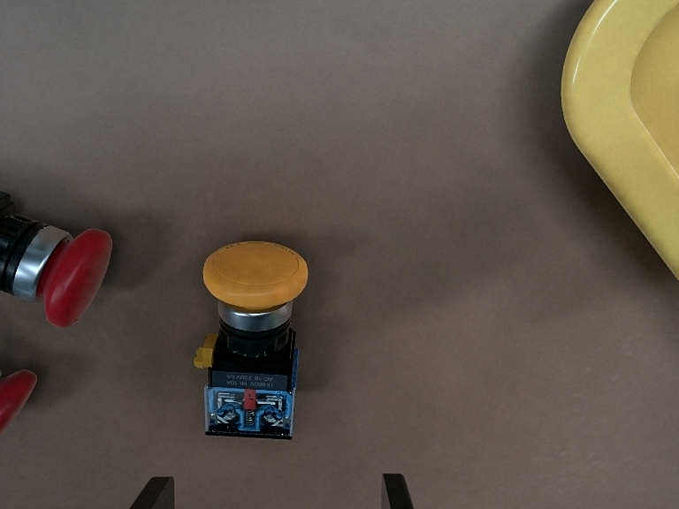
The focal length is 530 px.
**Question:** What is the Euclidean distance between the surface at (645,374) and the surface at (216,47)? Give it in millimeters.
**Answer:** about 235mm

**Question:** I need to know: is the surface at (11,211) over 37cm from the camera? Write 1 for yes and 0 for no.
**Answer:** 0

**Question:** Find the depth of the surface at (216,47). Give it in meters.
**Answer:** about 0.185m

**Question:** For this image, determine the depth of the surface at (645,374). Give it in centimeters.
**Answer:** about 24.9cm

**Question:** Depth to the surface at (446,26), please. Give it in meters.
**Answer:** about 0.184m

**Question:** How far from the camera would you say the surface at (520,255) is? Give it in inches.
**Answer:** about 8.7in

